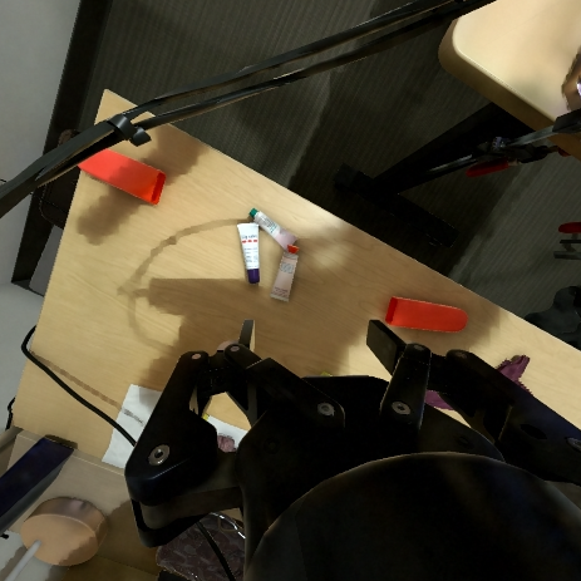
range delta pixel column 362, row 65 minus the pink tube @ column 281, row 285: 22.8 inches.
the small white tube @ column 269, row 223 observed depth: 10.9 inches.
the small white tube @ column 269, row 223 / the dark blue slab @ column 14, row 481 distance: 20.5 inches.
